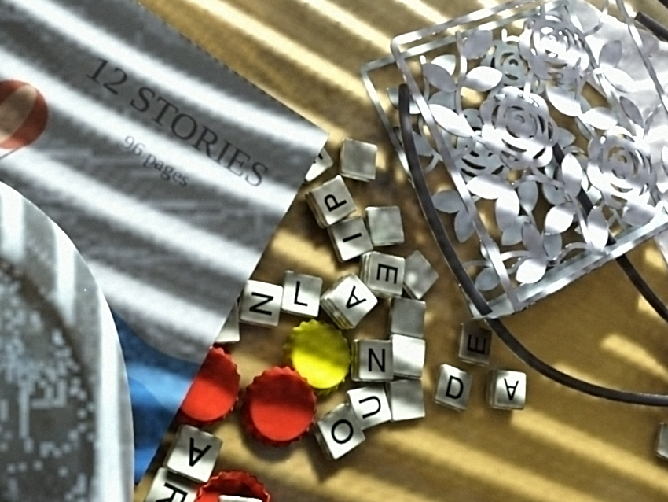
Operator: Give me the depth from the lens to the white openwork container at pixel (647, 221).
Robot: 43.1 centimetres
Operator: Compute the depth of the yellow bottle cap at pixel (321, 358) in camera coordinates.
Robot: 37.5 centimetres
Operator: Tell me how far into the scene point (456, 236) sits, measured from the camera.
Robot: 42.3 centimetres
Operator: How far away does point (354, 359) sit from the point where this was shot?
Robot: 38.6 centimetres
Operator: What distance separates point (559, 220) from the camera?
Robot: 40.7 centimetres
